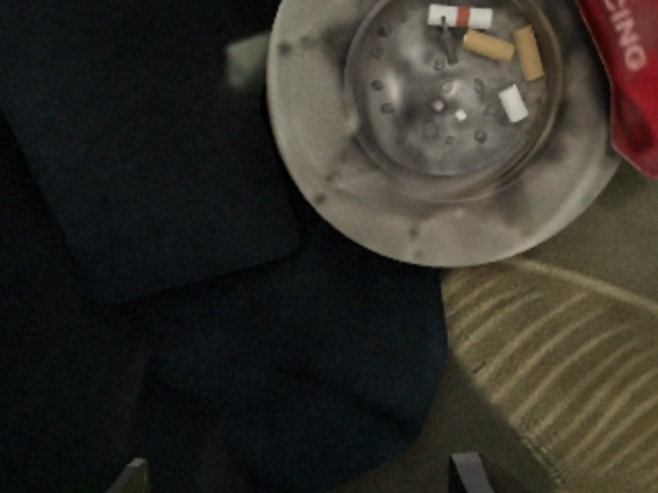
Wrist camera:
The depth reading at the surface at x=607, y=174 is 317 mm.
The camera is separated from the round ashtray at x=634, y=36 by 291 mm.
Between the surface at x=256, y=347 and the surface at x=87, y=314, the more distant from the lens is the surface at x=256, y=347.
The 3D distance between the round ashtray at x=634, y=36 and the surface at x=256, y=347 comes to 195 mm.
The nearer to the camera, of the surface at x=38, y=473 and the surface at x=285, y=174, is the surface at x=38, y=473.
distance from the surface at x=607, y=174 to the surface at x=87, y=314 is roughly 204 mm
